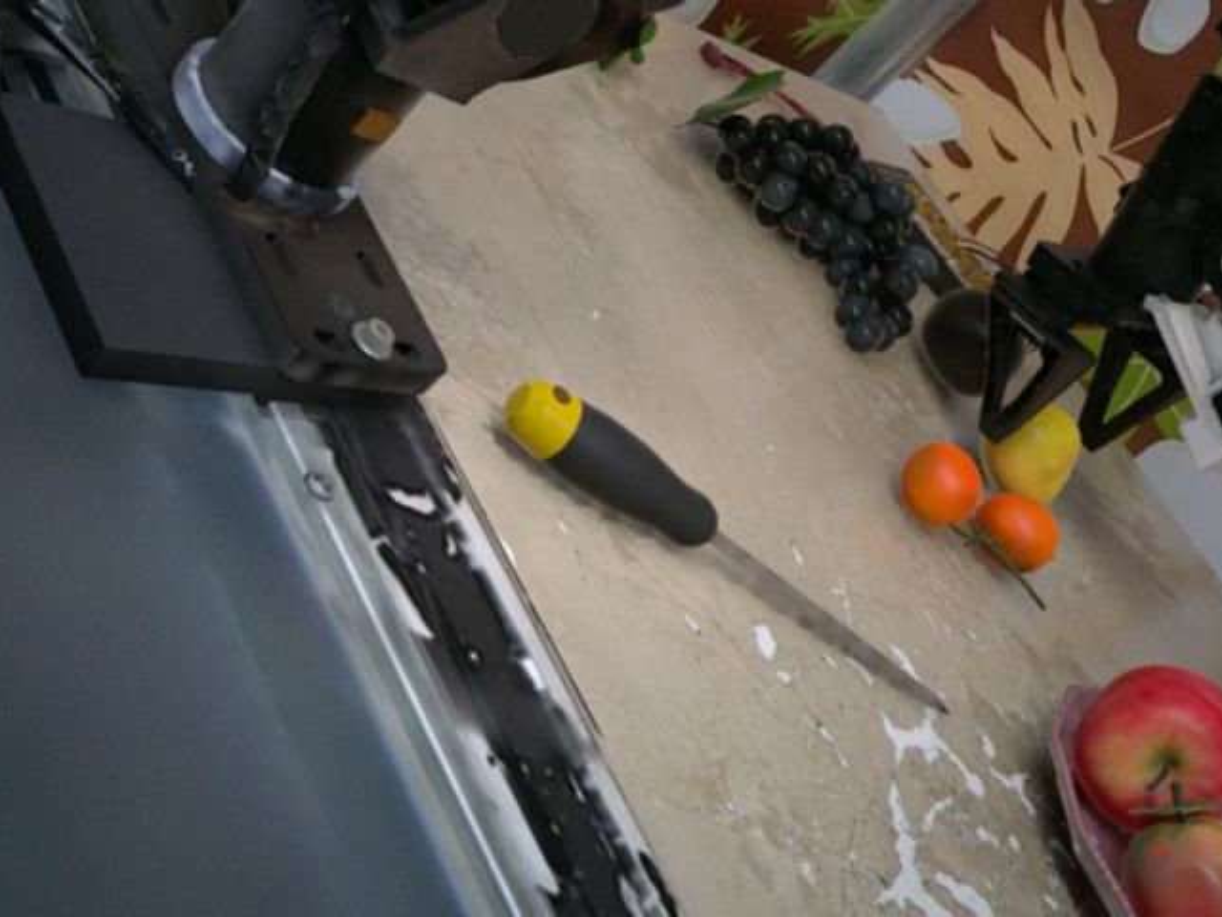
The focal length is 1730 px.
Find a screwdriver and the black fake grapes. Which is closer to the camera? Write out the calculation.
Screwdriver: pixel (596, 461), depth ≈ 61.0 cm
Black fake grapes: pixel (818, 174), depth ≈ 92.0 cm
Comparison: 61.0 < 92.0
Answer: screwdriver
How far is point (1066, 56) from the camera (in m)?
1.240
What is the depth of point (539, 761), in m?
0.515
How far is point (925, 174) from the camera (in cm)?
125.1
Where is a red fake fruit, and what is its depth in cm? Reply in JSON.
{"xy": [1180, 853], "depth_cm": 66.6}
